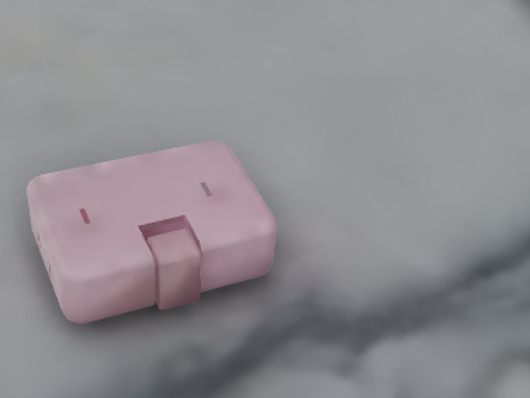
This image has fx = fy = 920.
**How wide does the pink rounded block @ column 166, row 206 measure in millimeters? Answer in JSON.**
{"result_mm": 66}

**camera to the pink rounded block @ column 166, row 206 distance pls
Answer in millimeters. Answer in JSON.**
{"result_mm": 270}

